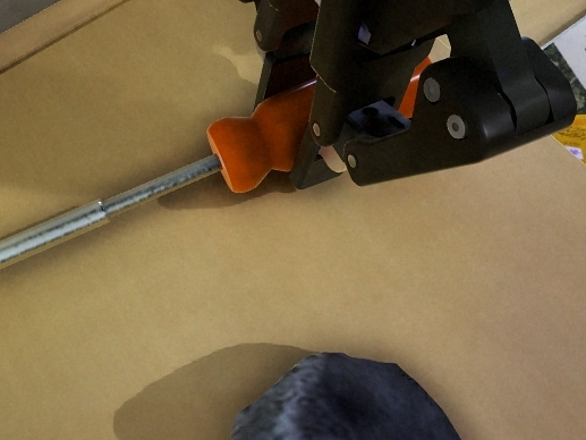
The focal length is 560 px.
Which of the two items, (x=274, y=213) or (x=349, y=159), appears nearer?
(x=349, y=159)

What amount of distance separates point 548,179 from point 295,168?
0.098m

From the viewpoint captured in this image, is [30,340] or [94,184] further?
[94,184]

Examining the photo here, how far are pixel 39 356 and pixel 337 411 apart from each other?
4.36 inches

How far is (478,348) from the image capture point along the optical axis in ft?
0.652

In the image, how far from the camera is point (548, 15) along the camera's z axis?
300 mm

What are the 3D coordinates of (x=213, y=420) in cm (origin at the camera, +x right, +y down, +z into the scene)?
(-2.7, 6.7, 18.8)

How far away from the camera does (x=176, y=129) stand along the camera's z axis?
0.232 meters

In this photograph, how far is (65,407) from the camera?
0.189 m

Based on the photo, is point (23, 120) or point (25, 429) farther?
point (23, 120)

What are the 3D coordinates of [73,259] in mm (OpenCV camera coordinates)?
(-84, 15, 209)

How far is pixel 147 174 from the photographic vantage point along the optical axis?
0.734 ft

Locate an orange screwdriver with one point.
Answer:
[271,136]

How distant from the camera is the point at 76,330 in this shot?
199 mm

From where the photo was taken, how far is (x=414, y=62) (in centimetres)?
16.3

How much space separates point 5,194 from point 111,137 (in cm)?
4.9

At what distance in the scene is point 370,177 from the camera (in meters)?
0.158

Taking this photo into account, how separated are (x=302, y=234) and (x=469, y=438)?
0.087 metres
